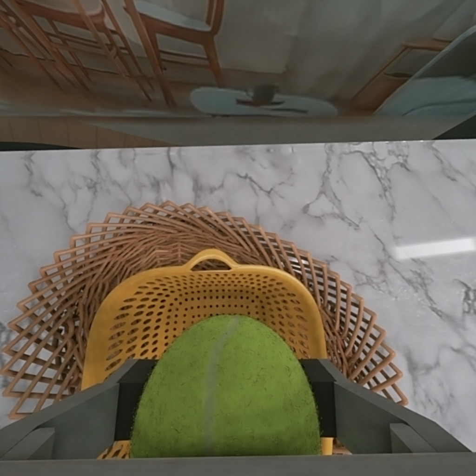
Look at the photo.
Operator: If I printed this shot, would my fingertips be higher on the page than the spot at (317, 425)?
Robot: Yes.
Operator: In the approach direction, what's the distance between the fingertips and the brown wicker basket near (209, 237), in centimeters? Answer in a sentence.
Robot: I'd say 8.9 cm.
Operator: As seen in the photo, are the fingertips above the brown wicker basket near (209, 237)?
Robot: No.
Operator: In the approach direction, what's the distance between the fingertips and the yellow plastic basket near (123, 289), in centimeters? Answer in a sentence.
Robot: I'd say 3.6 cm.
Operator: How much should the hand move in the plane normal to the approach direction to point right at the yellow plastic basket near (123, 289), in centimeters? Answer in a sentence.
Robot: Slide 7.4 cm to the left and 3.2 cm up.
